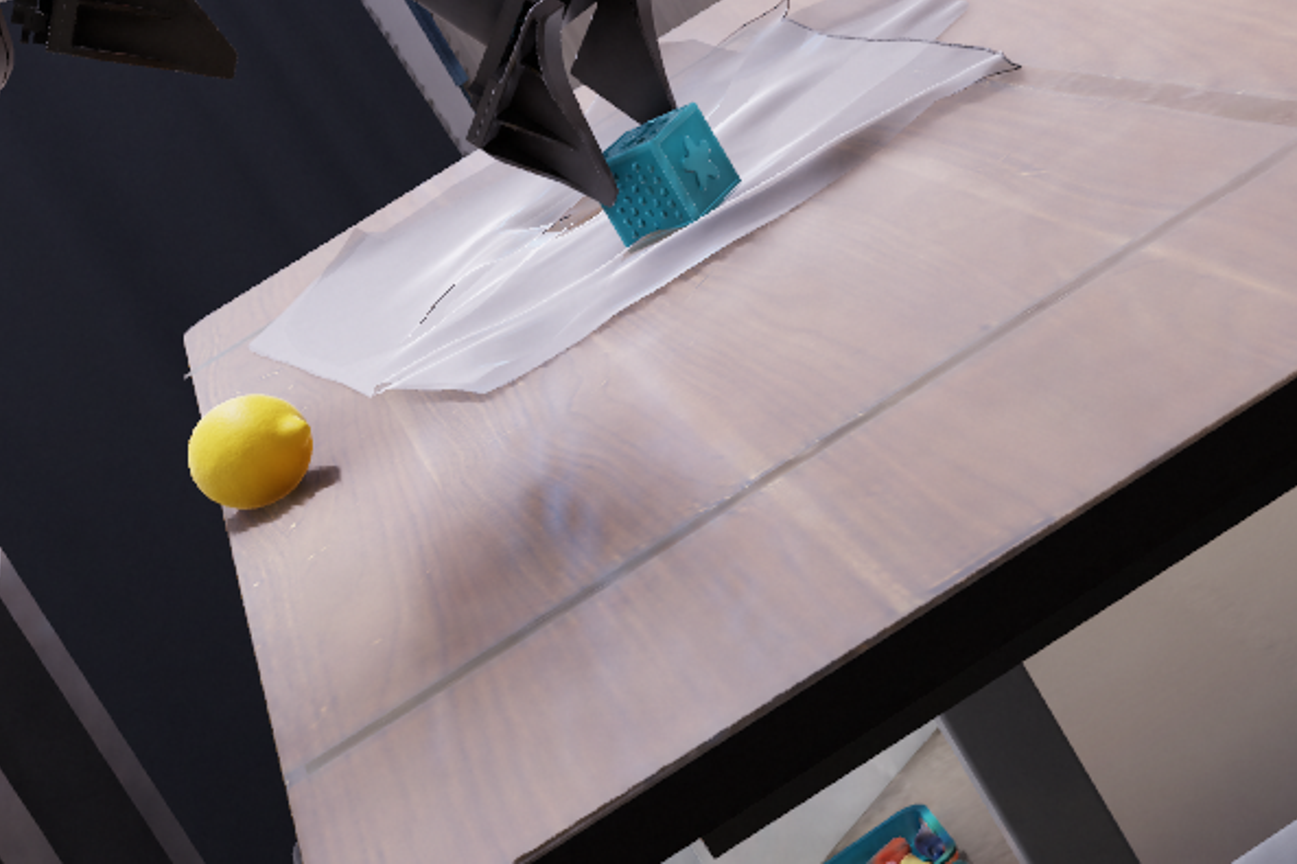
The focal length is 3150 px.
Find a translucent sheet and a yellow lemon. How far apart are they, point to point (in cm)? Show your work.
Translucent sheet: at (827, 66), depth ≈ 194.0 cm
Yellow lemon: at (248, 458), depth ≈ 165.2 cm
Difference in the image plane ≈ 40.0 cm
Depth difference = 194.0 - 165.2 = 28.8 cm
Straight-line distance = sqrt(difference in the image plane^2 + depth difference^2) = sqrt(40.0^2 + 28.8^2) = 49.3 cm
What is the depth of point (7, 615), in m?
1.901
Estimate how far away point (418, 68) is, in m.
3.638
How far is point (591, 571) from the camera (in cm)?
123.9
